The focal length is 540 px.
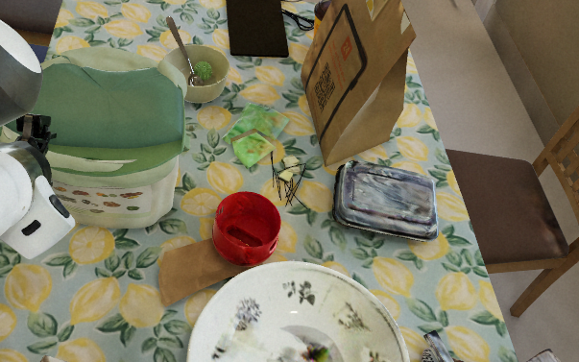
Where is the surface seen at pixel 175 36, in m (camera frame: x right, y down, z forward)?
(-0.255, -0.322, 1.203)

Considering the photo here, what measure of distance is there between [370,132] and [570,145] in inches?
30.33

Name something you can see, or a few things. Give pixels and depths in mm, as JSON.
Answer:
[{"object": "red cup", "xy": [246, 232], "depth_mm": 980}, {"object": "brown paper bag", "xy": [359, 57], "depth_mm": 1008}, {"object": "chair", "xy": [516, 207], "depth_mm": 1546}, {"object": "dark tablet", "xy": [257, 37], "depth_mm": 1364}, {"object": "pale green bag", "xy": [133, 62], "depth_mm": 876}]

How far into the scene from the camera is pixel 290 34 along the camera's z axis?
1407 mm

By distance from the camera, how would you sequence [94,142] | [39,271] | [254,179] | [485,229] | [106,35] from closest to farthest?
1. [94,142]
2. [39,271]
3. [254,179]
4. [106,35]
5. [485,229]

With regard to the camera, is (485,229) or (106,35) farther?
(485,229)

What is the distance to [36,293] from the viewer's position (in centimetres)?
86.5

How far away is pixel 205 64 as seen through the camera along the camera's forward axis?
47.60 inches

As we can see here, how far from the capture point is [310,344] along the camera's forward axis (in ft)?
2.858

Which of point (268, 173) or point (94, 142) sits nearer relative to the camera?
point (94, 142)

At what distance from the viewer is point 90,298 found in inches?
34.36

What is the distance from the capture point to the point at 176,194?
103.0 cm

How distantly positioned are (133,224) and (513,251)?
3.354 ft

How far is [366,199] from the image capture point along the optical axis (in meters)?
1.010

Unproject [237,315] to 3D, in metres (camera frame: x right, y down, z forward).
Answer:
(-0.083, 0.216, 0.862)

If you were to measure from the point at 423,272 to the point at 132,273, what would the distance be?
0.525 m

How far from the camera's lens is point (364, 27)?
1.003 m

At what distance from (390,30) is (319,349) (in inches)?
21.46
